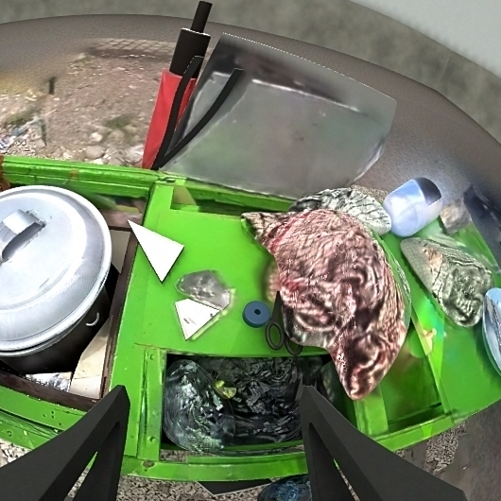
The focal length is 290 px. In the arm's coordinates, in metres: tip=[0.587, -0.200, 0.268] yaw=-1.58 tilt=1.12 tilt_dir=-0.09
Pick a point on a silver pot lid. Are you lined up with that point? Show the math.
Silver pot lid: pixel (22, 302)
Spot straight below the gripper: (185, 427)
Offset right in the picture ≈ -0.188 m
Offset up in the picture ≈ 0.095 m
Picture right, in the arm's axes = (cos(yaw), sin(yaw)) = (cos(-1.58), sin(-1.58)) = (-0.009, -1.000)
Picture up, in the arm's axes = (-sin(yaw), cos(yaw)) = (1.000, -0.009)
Move = offset right * picture right + offset up * picture up = -0.188 * (-0.009, -1.000) + 0.095 * (1.000, -0.009) = (0.097, 0.187) m
New position = tip + move = (0.587, -0.200) + (0.097, 0.187) = (0.684, -0.013) m
Distance to move = sqrt(0.097^2 + 0.187^2) = 0.211 m
Lined up (within 0.02 m)? 0.211 >= 0.02, so no
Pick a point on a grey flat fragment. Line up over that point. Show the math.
Grey flat fragment: pixel (208, 291)
Spot straight below the gripper: (185, 427)
Offset right in the picture ≈ 0.018 m
Offset up in the picture ≈ 0.156 m
Picture right, in the arm's axes = (cos(yaw), sin(yaw)) = (cos(-1.58), sin(-1.58)) = (-0.009, -1.000)
Picture up, in the arm's axes = (-sin(yaw), cos(yaw)) = (1.000, -0.009)
Move = offset right * picture right + offset up * picture up = 0.018 * (-0.009, -1.000) + 0.156 * (1.000, -0.009) = (0.156, -0.019) m
New position = tip + move = (0.587, -0.200) + (0.156, -0.019) = (0.743, -0.219) m
Distance to move = sqrt(0.156^2 + (-0.019)^2) = 0.157 m
Already lined up (within 0.02 m)? 0.157 >= 0.02, so no
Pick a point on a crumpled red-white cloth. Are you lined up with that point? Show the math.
Crumpled red-white cloth: pixel (336, 266)
Spot straight below the gripper: (185, 427)
Offset right in the picture ≈ 0.157 m
Offset up in the picture ≈ 0.160 m
Picture right, in the arm's axes = (cos(yaw), sin(yaw)) = (cos(-1.58), sin(-1.58)) = (-0.009, -1.000)
Picture up, in the arm's axes = (-sin(yaw), cos(yaw)) = (1.000, -0.009)
Move = offset right * picture right + offset up * picture up = 0.157 * (-0.009, -1.000) + 0.160 * (1.000, -0.009) = (0.159, -0.158) m
New position = tip + move = (0.587, -0.200) + (0.159, -0.158) = (0.746, -0.358) m
Distance to move = sqrt(0.159^2 + (-0.158)^2) = 0.224 m
Lined up (within 0.02 m)? 0.224 >= 0.02, so no
